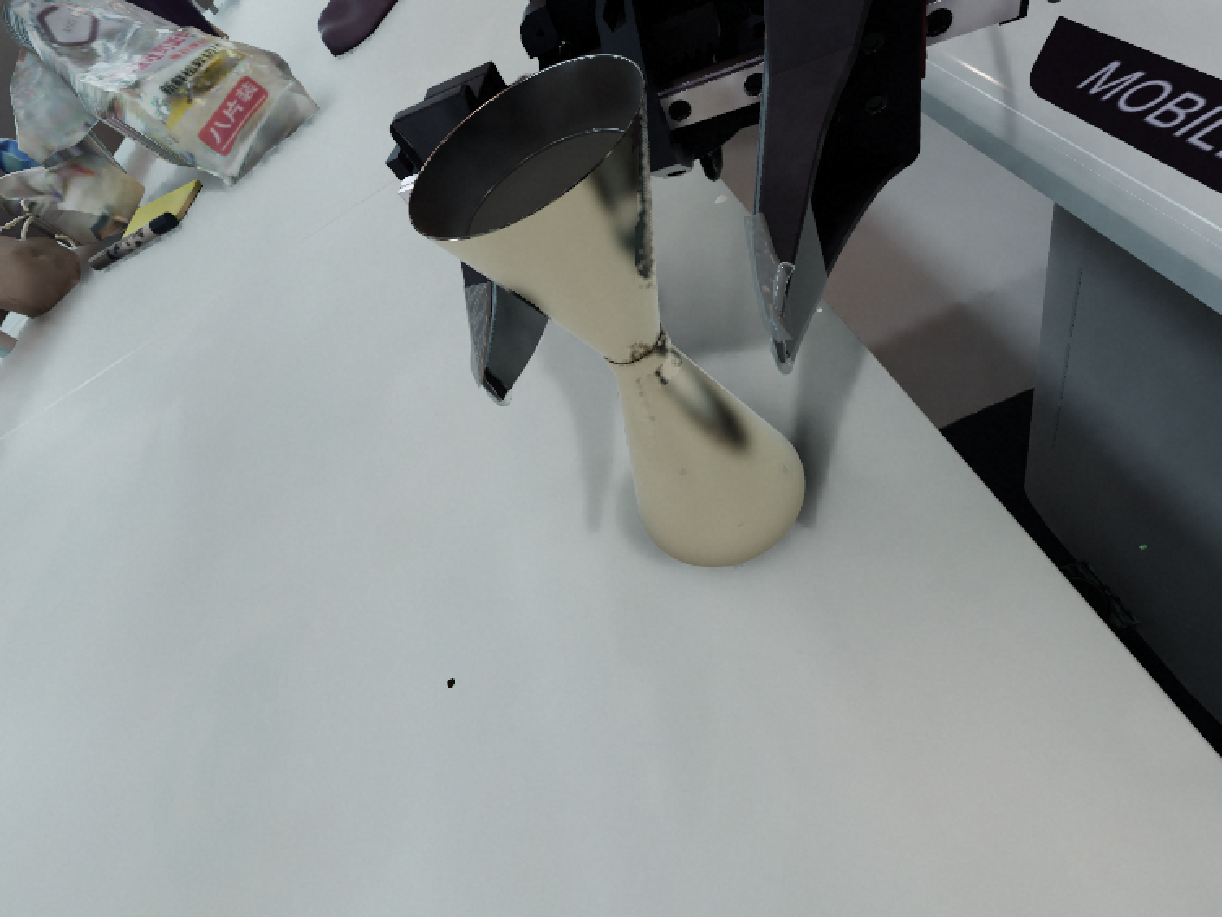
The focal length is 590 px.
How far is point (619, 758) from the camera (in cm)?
15.6
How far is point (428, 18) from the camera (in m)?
0.624
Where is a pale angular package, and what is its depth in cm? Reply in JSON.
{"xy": [49, 142], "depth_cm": 60.6}
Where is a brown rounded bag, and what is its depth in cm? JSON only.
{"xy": [52, 269], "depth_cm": 66.4}
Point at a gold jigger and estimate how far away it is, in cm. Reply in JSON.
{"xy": [515, 215], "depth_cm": 10.7}
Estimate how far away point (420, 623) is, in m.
0.209
